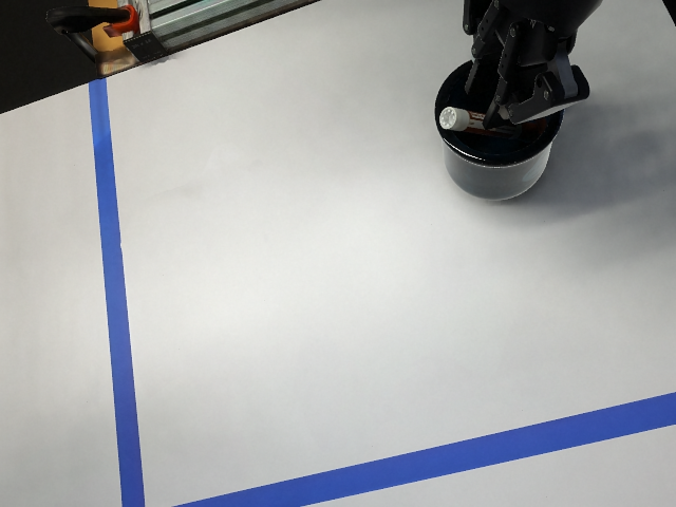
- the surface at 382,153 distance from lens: 23 inches.
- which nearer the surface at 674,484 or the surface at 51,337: The surface at 674,484.
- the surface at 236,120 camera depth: 25 inches.
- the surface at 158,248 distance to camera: 24 inches.
